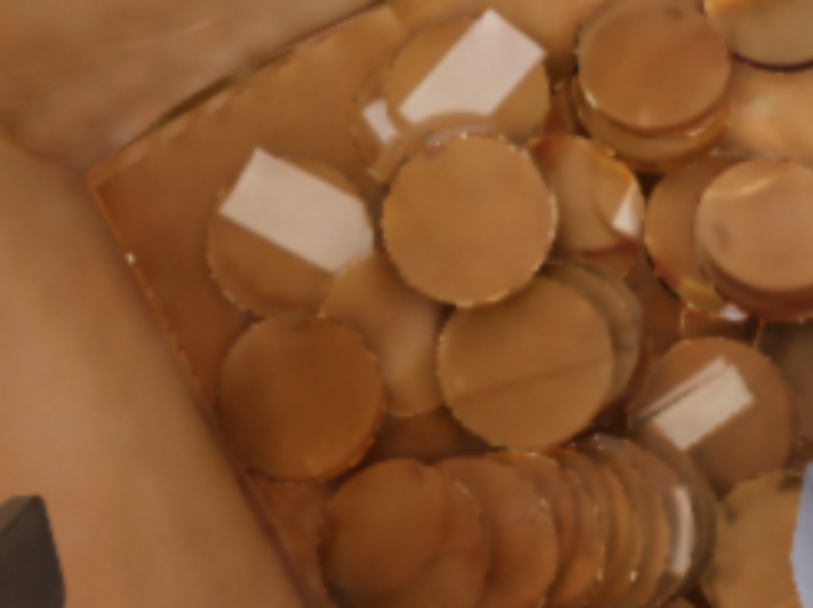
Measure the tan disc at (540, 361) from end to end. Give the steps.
Physical span ≈ 5.0 cm
Endpoints: (446, 400), (607, 335)
Span in pixels = √((607 − 446)² + (400 − 335)²) = 174 px
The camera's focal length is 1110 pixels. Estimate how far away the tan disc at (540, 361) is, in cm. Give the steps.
Depth = focal length × physical span ÷ span in pixels = 1110 × 5.0 ÷ 174 = 31.9 cm
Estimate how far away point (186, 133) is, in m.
0.343
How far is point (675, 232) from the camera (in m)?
0.328
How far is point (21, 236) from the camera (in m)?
0.265
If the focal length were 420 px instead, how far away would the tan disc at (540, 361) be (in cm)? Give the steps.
Depth = focal length × physical span ÷ span in pixels = 420 × 5.0 ÷ 174 = 12.1 cm
